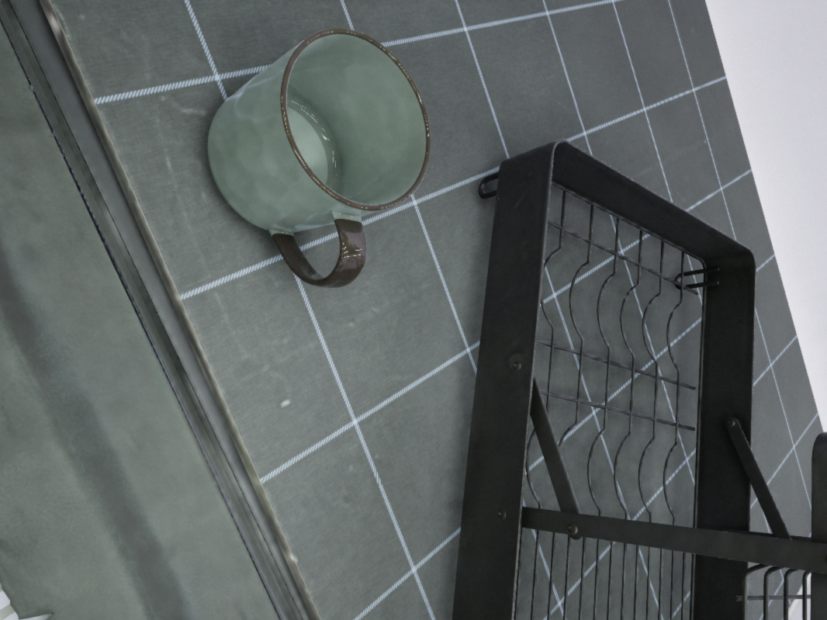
I'd like to know the width of the grey green cup near (x=289, y=168). Reply in plain English.
Something like 11.4 centimetres.
How far into the scene is the grey green cup near (x=289, y=168), counting from the camera? Reply in plain English.
34.5 centimetres or so.
